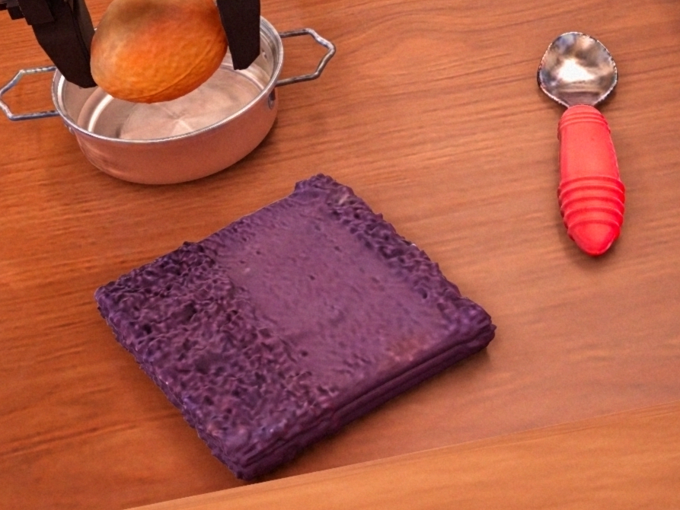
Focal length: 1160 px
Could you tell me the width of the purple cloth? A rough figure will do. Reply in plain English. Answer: The breadth of the purple cloth is about 0.10 meters.
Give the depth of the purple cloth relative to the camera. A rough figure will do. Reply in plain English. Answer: The depth of the purple cloth is 0.38 meters.
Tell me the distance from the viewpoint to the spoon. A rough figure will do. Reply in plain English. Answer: From the viewpoint of this photo, the spoon is 0.42 meters away.
